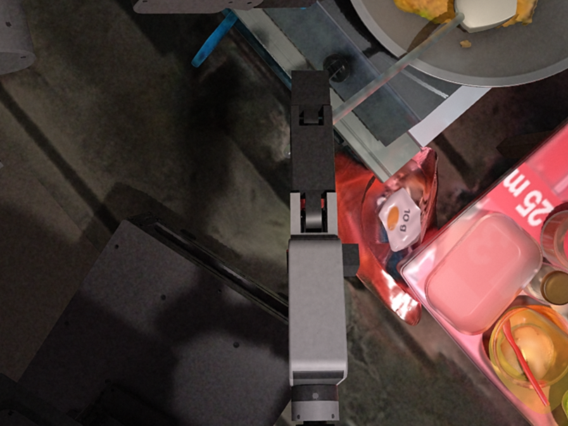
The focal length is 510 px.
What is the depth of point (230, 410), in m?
1.099
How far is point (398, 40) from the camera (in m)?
0.644
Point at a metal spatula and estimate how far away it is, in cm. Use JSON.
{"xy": [485, 0], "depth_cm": 66.5}
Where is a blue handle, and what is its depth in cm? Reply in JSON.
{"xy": [202, 56], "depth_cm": 102.5}
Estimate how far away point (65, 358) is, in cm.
109.8
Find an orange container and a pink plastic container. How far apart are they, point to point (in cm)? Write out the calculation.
Orange container: pixel (544, 349), depth ≈ 81.3 cm
Pink plastic container: pixel (485, 255), depth ≈ 84.4 cm
Difference across the image ≈ 16.7 cm
Depth difference = 84.4 - 81.3 = 3.1 cm
Straight-line distance = √(difference across the image² + depth difference²) = √(16.7² + 3.1²) = 17.0 cm
